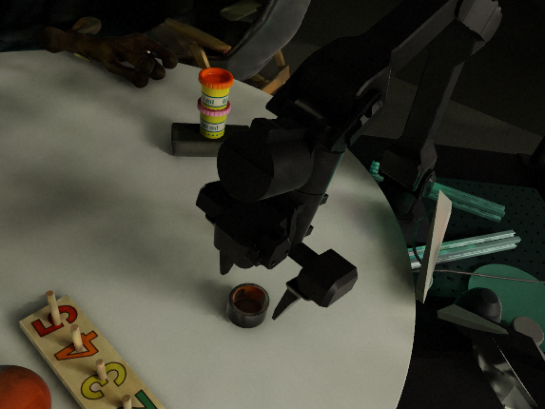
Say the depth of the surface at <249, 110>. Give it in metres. The range from the camera to the surface at <249, 110> is 0.880 meters.
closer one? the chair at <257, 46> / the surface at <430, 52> Comparing the chair at <257, 46> with the surface at <430, 52>, the nearer to the camera is the surface at <430, 52>.
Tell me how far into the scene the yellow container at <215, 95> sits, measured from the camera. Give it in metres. Seen from the camera, the yellow container at <215, 95> lies at a depth of 0.693 meters.
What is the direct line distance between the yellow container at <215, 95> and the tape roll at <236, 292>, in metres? The distance of the yellow container at <215, 95> from the tape roll at <236, 292> is about 0.298 meters.
